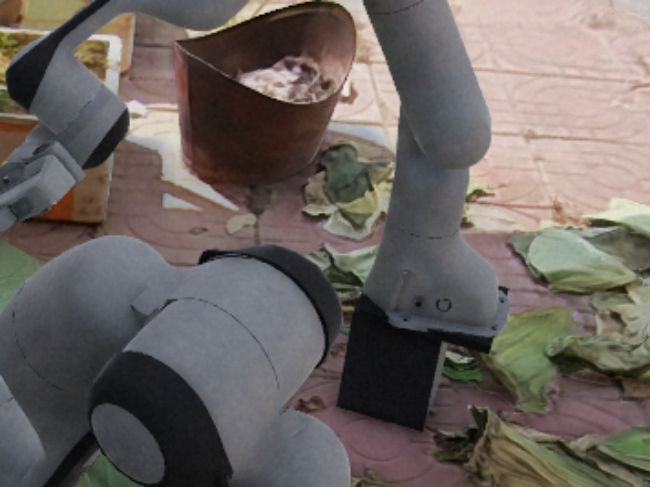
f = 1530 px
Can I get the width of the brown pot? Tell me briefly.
Looks like 0.33 m.

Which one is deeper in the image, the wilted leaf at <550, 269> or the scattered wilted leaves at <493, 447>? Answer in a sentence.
The wilted leaf is further away.

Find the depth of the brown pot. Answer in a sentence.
The depth is 3.25 m.

